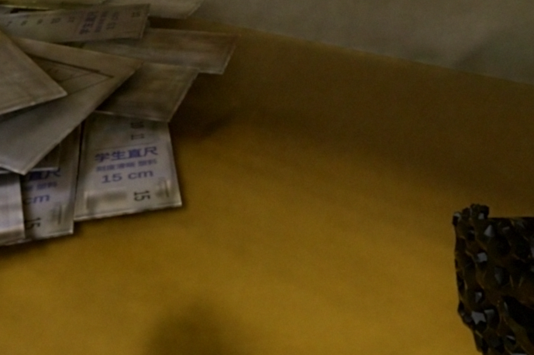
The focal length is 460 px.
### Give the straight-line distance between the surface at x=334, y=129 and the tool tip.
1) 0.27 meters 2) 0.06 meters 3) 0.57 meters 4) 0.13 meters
4

